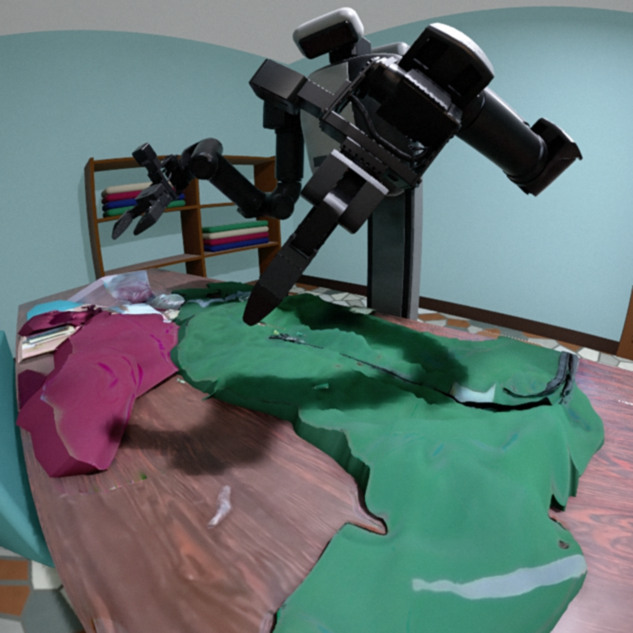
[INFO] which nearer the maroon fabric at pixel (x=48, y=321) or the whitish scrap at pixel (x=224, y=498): The whitish scrap
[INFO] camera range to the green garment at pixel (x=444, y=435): 13.1 inches
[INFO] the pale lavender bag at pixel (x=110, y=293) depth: 36.4 inches
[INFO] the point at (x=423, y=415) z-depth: 16.7 inches
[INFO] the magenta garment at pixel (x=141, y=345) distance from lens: 24.0 inches
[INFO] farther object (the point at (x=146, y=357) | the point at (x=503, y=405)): The point at (x=146, y=357)
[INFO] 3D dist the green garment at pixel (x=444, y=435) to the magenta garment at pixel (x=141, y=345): 23.6 inches
